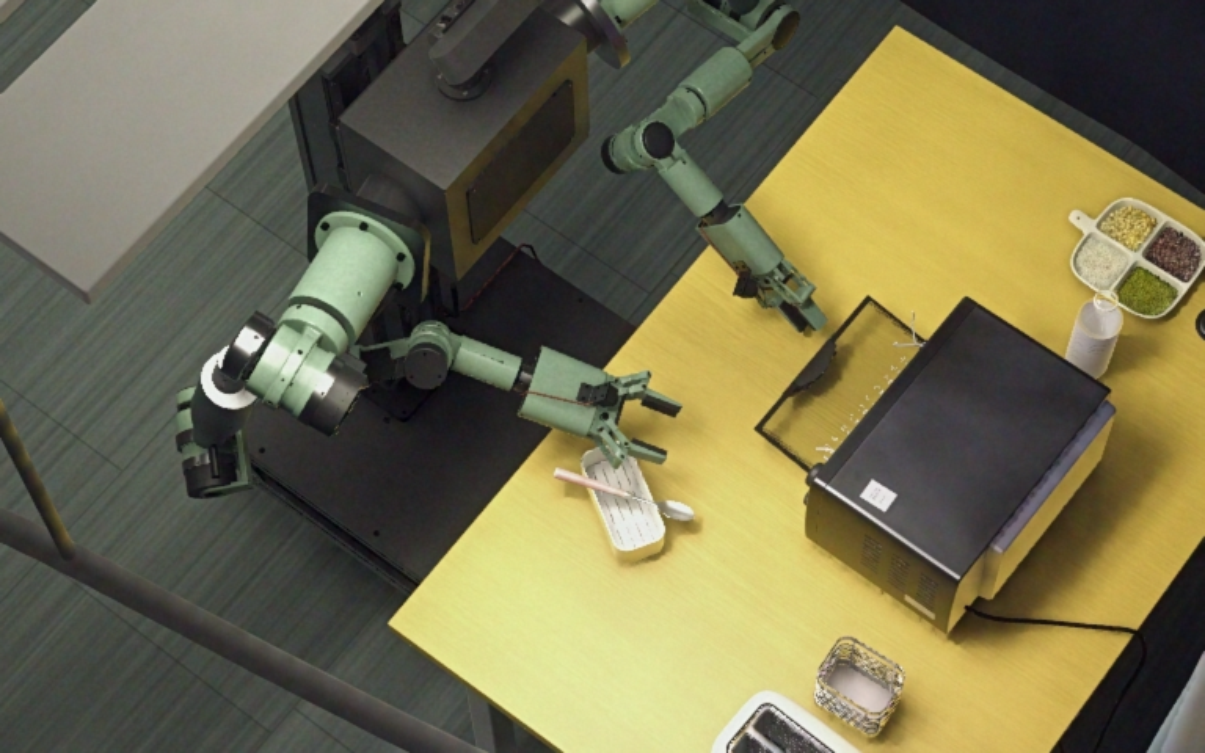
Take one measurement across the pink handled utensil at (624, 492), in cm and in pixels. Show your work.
True size ≈ 19.5 cm
Opposite edges: (555, 470), (695, 516)
Apparent size = √((695 - 555)² + (516 - 470)²) = 147 px
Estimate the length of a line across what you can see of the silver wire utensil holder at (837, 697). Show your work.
True size ≈ 10.8 cm
Opposite edges: (821, 663), (894, 709)
Apparent size = √((894 - 821)² + (709 - 663)²) = 86 px
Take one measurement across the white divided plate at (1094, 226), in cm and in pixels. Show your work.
True size ≈ 19.4 cm
Opposite edges: (1070, 215), (1188, 288)
Apparent size = √((1188 - 1070)² + (288 - 215)²) = 139 px
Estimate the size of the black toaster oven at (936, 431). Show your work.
True size ≈ 38.1 cm
Opposite edges: (837, 558), (1018, 328)
Apparent size = √((1018 - 837)² + (558 - 328)²) = 293 px
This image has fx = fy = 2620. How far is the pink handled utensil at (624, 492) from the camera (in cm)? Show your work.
Depth = focal length · true size / apparent size = 2620 · 19.5 / 147 = 347.6 cm
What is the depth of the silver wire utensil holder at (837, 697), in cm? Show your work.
Depth = focal length · true size / apparent size = 2620 · 10.8 / 86 = 329.0 cm
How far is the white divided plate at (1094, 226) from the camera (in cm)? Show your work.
Depth = focal length · true size / apparent size = 2620 · 19.4 / 139 = 365.7 cm
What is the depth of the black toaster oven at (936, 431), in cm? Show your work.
Depth = focal length · true size / apparent size = 2620 · 38.1 / 293 = 340.7 cm
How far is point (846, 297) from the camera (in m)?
3.663
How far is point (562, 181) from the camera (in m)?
4.628
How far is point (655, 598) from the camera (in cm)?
346.4
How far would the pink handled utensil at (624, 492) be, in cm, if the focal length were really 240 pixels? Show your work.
Depth = focal length · true size / apparent size = 240 · 19.5 / 147 = 31.8 cm
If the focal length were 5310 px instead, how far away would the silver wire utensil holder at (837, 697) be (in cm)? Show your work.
Depth = focal length · true size / apparent size = 5310 · 10.8 / 86 = 666.8 cm
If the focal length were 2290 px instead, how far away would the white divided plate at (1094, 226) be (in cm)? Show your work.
Depth = focal length · true size / apparent size = 2290 · 19.4 / 139 = 319.6 cm
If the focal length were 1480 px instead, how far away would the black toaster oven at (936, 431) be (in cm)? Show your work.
Depth = focal length · true size / apparent size = 1480 · 38.1 / 293 = 192.5 cm
